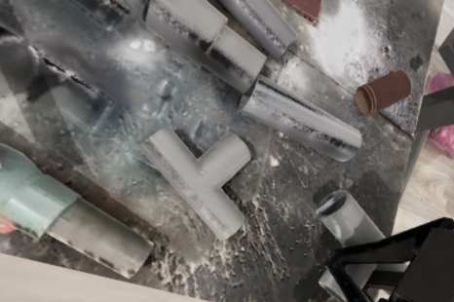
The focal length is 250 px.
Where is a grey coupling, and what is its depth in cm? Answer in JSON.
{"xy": [229, 52], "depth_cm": 17.3}
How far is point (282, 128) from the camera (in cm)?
20.1
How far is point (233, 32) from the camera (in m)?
0.176
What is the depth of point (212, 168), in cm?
17.0
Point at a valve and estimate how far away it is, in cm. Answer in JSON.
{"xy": [75, 226], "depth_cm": 13.8}
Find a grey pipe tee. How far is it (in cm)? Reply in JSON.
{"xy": [356, 226], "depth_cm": 16.4}
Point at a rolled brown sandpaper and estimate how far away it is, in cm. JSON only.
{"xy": [374, 92], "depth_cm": 24.3}
